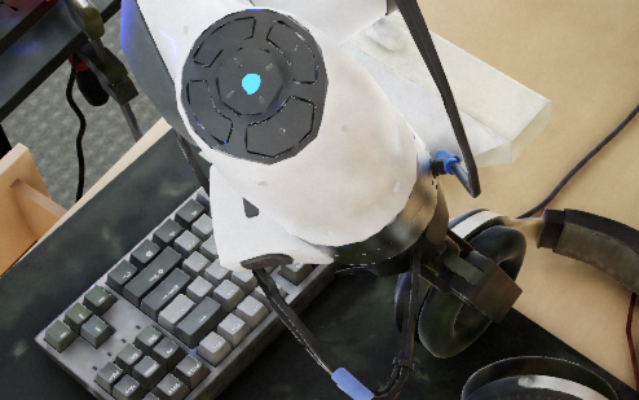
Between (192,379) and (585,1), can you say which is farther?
(585,1)

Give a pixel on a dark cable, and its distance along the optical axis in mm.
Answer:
[567,176], 989 mm

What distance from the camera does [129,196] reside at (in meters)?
1.020

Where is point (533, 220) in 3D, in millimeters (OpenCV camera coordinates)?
(155, 15, 919)

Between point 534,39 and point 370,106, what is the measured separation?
0.525m

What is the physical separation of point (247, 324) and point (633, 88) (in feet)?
1.256

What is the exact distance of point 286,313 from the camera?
72.3cm

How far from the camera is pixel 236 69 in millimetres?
565

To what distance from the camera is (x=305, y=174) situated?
57.1cm

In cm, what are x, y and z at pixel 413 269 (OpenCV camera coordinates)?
(5.4, 4.1, 73.6)

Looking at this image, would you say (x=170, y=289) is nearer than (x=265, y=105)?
No

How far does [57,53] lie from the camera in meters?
1.161

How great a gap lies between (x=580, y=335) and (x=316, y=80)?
43.3cm

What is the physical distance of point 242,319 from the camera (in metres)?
0.910

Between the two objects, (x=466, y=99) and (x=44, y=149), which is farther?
(x=44, y=149)

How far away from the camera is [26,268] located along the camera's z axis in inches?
38.93

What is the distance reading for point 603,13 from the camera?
1092mm
